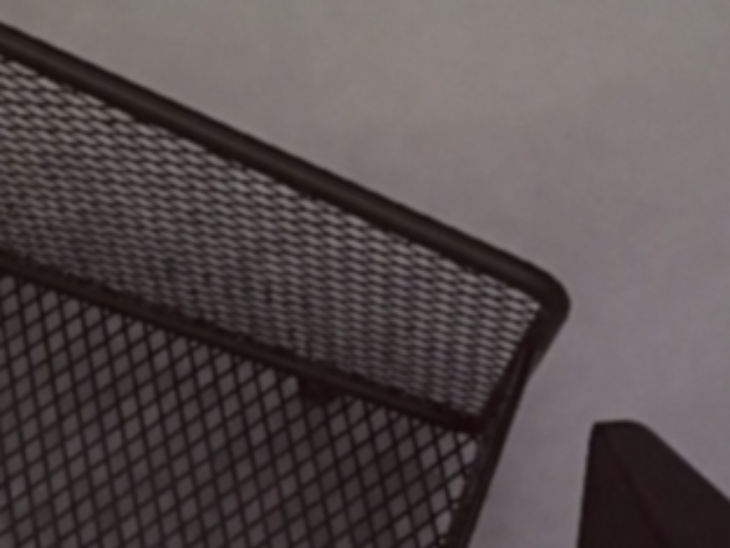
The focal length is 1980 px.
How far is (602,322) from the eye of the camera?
13.22 inches

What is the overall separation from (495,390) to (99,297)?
0.227ft

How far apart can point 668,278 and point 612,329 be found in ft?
0.04

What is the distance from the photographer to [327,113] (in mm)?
349

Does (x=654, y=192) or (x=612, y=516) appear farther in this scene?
(x=654, y=192)

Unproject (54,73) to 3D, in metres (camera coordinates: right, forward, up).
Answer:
(-0.038, 0.243, 0.025)

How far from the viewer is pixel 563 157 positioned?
347mm

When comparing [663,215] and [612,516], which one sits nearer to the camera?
[612,516]

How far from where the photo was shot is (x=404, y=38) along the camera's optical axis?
0.35 meters

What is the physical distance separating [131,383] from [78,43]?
2.56 inches

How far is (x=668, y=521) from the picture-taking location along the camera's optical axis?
10.0cm

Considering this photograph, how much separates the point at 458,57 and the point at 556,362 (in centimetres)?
5.9

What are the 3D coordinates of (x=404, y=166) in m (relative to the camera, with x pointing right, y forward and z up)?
(0.007, 0.345, 0.019)

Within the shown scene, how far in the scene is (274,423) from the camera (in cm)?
32.7

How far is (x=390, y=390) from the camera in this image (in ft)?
1.03

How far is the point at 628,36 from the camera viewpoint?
35.6 cm
